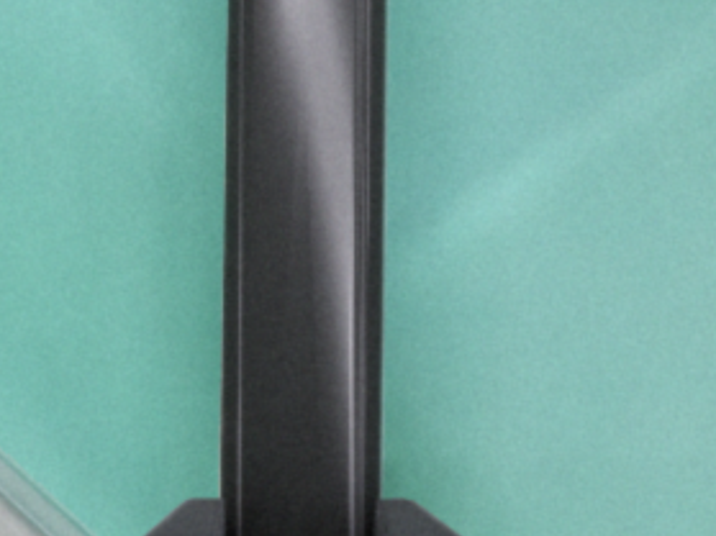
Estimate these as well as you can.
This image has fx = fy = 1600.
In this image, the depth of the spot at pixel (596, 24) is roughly 7 in.
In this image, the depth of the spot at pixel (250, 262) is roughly 5 in.
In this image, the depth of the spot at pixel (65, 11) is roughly 7 in.
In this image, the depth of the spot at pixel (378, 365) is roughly 5 in.
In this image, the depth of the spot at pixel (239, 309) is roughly 5 in.
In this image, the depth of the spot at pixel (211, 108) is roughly 7 in.
